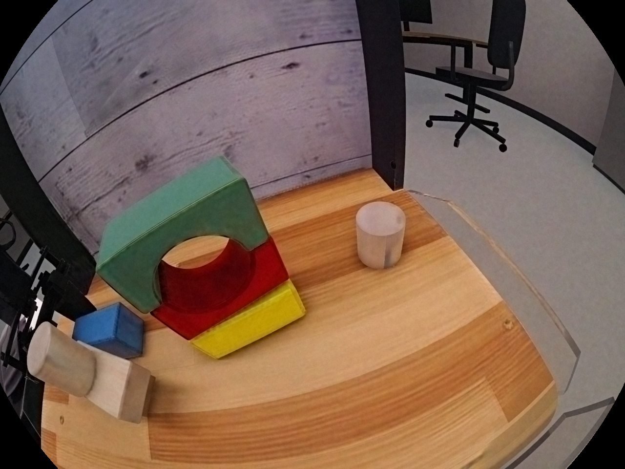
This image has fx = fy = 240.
Tell me how far into the scene the red block at (183, 310) sits, measured from the camera.
Around 8.3 cm.

Tell me how far into the scene the white wooden cylinder at (80, 358) sits, measured from the camera.
Around 6.2 cm.

Tell me how far into the scene the yellow block at (232, 333) sits, measured from the camera.
Around 10.5 cm.

Tell me how far into the scene the flat wooden block at (126, 376) sits, measured from the camera.
Around 6.7 cm.

